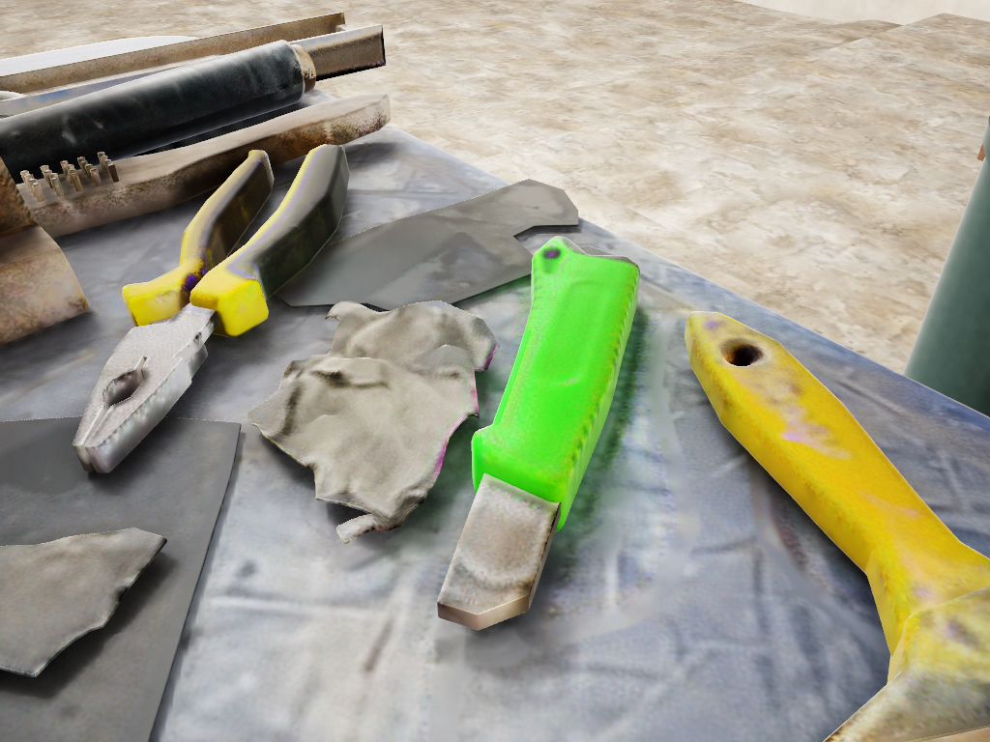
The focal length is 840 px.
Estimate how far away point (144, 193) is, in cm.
34.1
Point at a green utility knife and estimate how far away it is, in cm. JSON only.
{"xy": [490, 552], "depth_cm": 17.9}
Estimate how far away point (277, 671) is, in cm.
17.0
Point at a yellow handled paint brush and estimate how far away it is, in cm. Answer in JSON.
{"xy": [922, 615], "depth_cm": 15.7}
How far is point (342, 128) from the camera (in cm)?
38.5
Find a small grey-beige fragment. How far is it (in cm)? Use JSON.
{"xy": [34, 584], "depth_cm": 18.3}
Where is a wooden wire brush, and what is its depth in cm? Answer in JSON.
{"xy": [355, 114], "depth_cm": 38.7}
